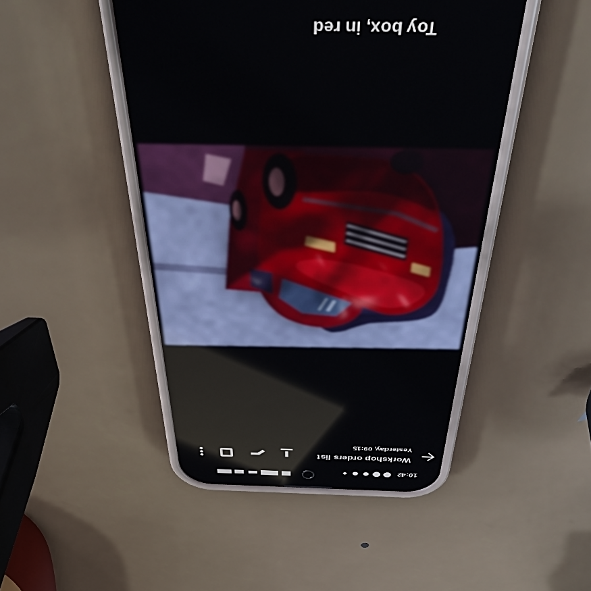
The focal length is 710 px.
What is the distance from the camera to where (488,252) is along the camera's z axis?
0.16 m

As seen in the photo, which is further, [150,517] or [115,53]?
[150,517]

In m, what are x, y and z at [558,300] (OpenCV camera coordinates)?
(0.065, 0.001, 0.177)

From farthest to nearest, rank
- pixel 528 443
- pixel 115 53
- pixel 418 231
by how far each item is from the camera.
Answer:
pixel 528 443 → pixel 418 231 → pixel 115 53

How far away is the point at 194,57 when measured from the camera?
5.29 inches

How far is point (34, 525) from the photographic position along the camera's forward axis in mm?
239

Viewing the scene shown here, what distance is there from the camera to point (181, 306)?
6.68 inches

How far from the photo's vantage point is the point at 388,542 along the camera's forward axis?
0.24m

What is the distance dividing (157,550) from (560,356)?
150 mm

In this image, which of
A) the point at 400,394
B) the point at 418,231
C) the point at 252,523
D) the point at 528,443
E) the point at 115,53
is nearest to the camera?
the point at 115,53

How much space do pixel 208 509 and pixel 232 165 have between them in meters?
0.13

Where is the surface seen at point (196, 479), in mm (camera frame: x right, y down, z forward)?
(-29, 54, 207)

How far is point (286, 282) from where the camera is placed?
0.538ft

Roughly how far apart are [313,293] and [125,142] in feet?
0.18

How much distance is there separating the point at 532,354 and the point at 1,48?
145mm

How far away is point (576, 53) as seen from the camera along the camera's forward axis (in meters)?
0.14

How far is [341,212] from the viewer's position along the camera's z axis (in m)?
0.15

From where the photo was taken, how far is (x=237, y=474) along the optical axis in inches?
8.05

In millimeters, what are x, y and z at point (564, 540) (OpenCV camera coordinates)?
(88, 80, 233)

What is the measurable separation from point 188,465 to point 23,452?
0.10m

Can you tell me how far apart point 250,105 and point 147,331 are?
7.4 centimetres

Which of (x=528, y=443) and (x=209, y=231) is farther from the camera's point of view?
(x=528, y=443)

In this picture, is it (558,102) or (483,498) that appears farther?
(483,498)
